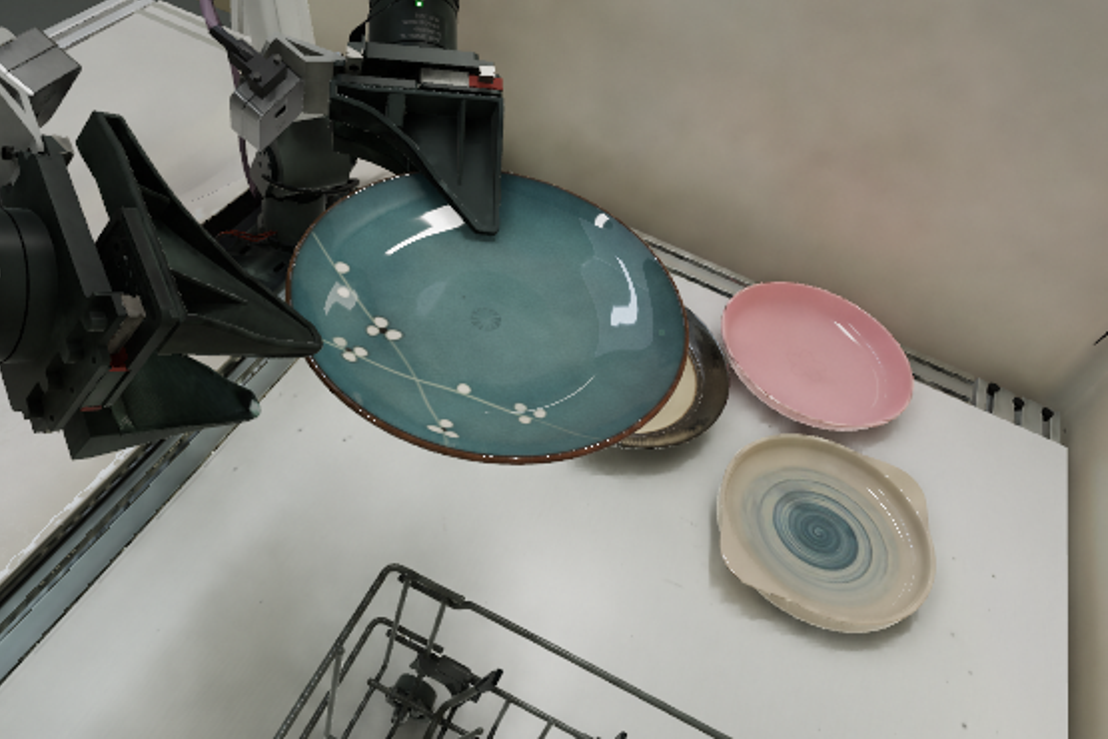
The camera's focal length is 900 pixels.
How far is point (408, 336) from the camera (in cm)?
47.5
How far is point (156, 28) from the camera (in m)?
1.173
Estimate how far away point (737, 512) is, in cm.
78.8
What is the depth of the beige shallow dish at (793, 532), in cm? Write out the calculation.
Physical size ≈ 18.8 cm
Edge pixels: (719, 492), (933, 576)
Size in the image = √((933 - 719)² + (576 - 492)²) = 230 px
Depth = focal length × physical size / size in the image = 900 × 18.8 / 230 = 73.6 cm
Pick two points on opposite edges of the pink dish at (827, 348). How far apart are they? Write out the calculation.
Physical size ≈ 20.0 cm
Edge pixels: (722, 311), (908, 403)
Size in the image = √((908 - 722)² + (403 - 311)²) = 208 px
